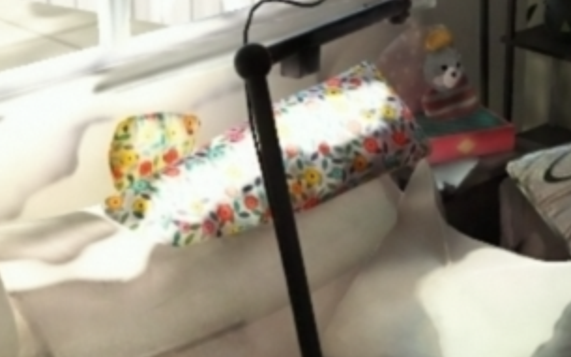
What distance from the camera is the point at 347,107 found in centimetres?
363.3

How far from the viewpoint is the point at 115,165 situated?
359.0 centimetres

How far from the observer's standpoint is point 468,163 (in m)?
3.923

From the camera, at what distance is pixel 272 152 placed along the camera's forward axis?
217.6 cm

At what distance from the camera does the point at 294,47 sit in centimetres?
225.6

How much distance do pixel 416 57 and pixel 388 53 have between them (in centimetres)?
8.4

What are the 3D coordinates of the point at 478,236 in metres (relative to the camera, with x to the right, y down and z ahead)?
(0.421, 0.127, 3.980)

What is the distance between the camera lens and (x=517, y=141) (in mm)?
4057

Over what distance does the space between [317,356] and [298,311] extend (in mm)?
57

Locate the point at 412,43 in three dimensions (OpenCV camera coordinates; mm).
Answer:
(278, -295, 3973)

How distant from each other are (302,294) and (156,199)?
1.286m

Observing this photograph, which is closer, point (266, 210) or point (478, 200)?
point (266, 210)

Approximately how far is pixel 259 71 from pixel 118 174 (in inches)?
56.89

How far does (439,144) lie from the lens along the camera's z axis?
12.839ft

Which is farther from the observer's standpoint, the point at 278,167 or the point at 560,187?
the point at 560,187

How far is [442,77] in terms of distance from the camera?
12.762 ft

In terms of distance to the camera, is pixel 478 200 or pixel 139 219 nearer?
pixel 139 219
